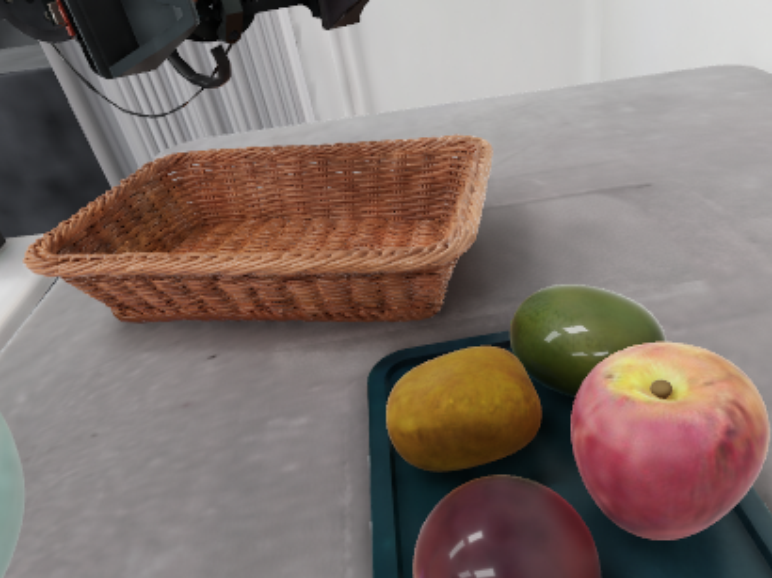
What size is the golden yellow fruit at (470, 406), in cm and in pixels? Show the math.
Actual size ≈ 6.8 cm
Edges: (388, 434), (534, 386)
Size in pixels = sqrt((534 - 388)^2 + (434 - 386)^2) = 154 px
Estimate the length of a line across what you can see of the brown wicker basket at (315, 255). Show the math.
Actual size ≈ 29.0 cm
Edges: (24, 252), (478, 225)
Size in pixels = sqrt((478 - 24)^2 + (252 - 225)^2) = 455 px
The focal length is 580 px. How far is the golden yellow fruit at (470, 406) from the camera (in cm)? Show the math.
Distance from the camera = focal length * actual size / size in pixels = 580 * 6.8 / 154 = 25.6 cm
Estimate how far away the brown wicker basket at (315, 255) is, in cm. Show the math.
Distance from the camera = focal length * actual size / size in pixels = 580 * 29.0 / 455 = 37.0 cm
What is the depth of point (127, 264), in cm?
34.7
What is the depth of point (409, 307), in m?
0.374
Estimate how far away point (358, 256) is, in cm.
32.9
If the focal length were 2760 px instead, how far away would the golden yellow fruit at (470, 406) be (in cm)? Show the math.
Distance from the camera = focal length * actual size / size in pixels = 2760 * 6.8 / 154 = 121.9 cm
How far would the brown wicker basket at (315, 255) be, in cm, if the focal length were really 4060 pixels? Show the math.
Distance from the camera = focal length * actual size / size in pixels = 4060 * 29.0 / 455 = 258.8 cm
